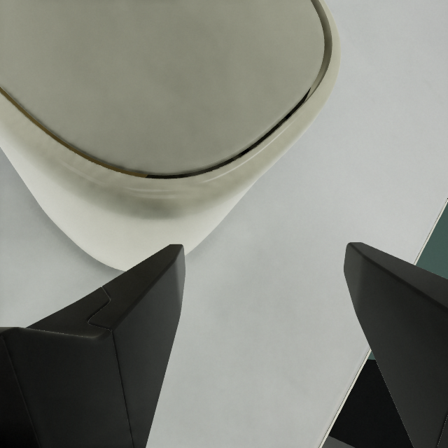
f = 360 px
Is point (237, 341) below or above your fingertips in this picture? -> below
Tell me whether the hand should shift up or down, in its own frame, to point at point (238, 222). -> down
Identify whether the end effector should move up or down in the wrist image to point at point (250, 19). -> up
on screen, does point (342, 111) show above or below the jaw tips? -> above
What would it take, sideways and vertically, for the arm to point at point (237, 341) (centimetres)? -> left: 1, down: 10
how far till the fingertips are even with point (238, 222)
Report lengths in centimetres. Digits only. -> 13
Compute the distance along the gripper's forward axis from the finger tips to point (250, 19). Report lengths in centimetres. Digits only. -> 5
